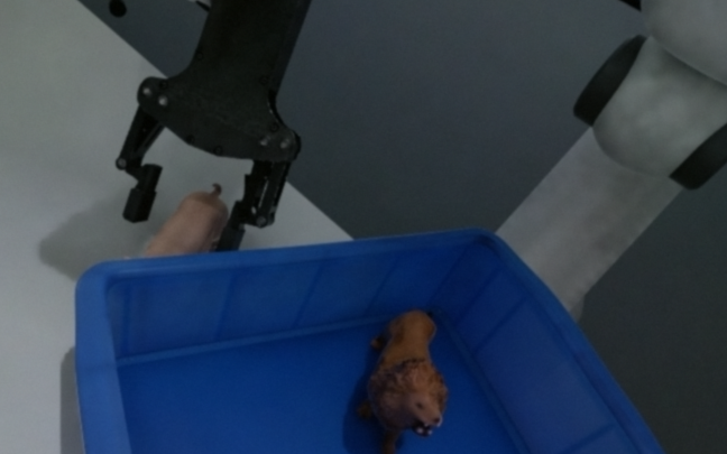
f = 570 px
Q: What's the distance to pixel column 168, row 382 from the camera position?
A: 11 inches
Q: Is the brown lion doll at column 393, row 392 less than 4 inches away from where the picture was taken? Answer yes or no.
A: no
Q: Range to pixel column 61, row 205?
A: 14 inches
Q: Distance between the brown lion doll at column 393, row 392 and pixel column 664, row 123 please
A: 19 inches
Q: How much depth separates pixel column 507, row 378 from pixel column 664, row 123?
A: 10 inches
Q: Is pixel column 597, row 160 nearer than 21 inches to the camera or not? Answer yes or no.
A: no
